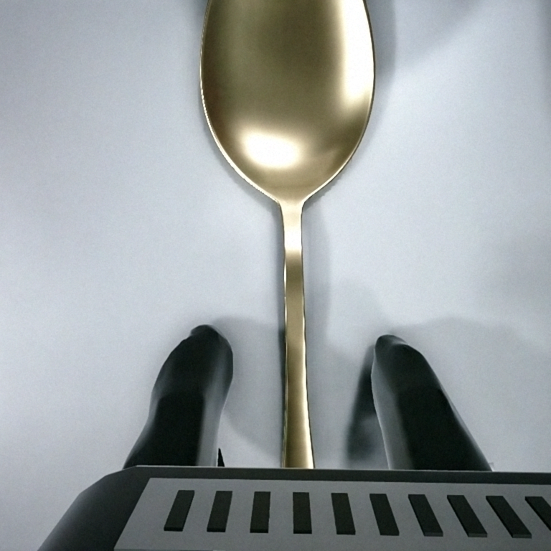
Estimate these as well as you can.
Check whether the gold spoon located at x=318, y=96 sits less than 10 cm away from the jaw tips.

yes

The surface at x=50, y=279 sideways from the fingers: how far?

6.8 cm left

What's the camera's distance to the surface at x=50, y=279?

roughly 13.6 cm

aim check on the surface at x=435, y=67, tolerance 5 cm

no

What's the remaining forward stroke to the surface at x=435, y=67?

roughly 4.8 cm

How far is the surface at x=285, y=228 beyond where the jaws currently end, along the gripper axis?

roughly 1.4 cm

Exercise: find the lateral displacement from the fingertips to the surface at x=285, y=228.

0.3 cm left

